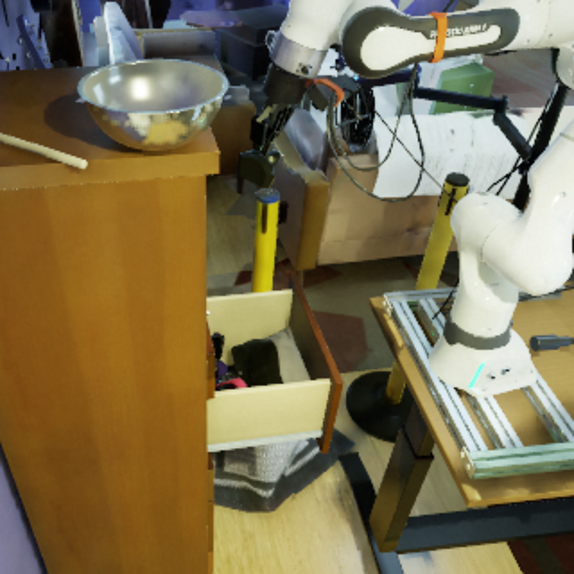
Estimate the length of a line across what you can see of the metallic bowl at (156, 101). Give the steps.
Real size: about 16.9 cm
Edges: (86, 104), (220, 104)
Size in the image = 220 - 86 = 134 px
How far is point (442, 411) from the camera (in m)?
1.24
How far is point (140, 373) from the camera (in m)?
1.04
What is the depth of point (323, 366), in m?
1.23
